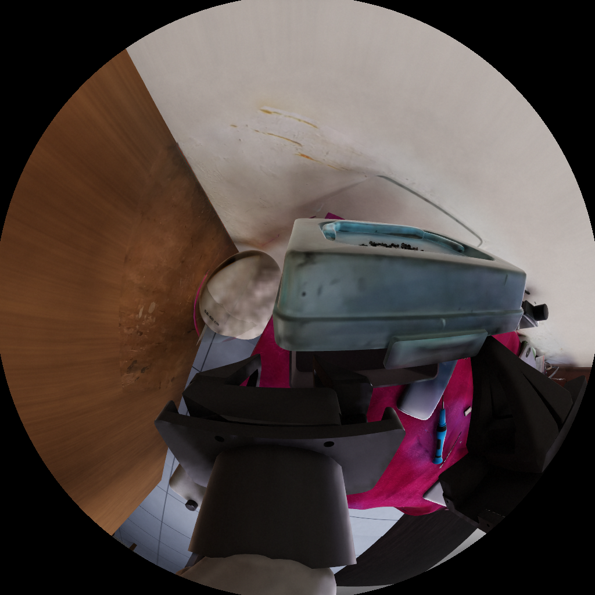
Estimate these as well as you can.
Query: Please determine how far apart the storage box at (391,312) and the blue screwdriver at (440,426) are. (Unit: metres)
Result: 0.279
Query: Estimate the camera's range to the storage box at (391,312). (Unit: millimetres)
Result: 71
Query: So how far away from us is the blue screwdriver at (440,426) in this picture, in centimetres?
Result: 20.6
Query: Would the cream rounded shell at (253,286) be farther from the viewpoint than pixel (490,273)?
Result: yes
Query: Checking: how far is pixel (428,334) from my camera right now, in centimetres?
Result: 7.3
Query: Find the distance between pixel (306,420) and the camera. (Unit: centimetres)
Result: 6.8
